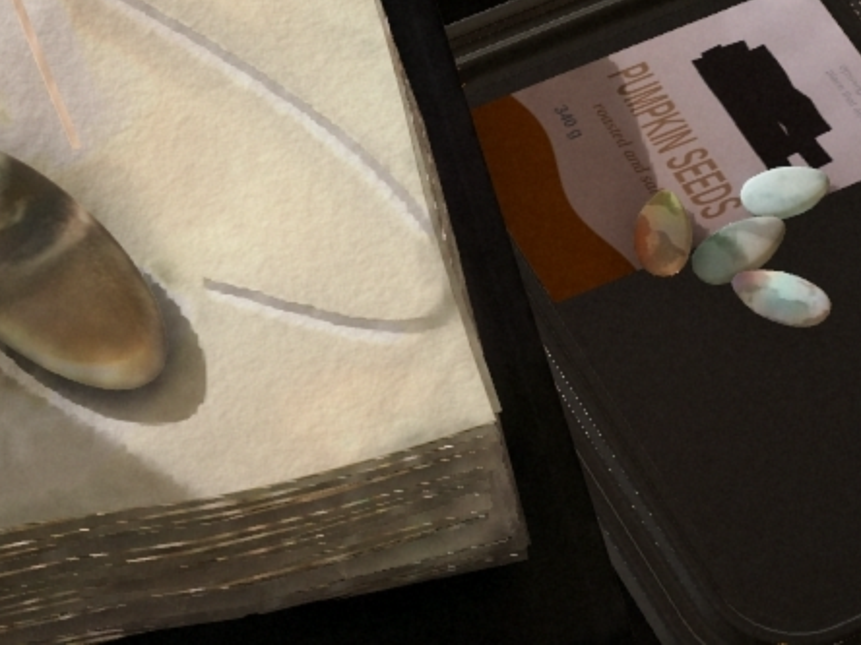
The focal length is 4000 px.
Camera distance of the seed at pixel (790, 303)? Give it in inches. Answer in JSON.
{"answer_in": 31.8}
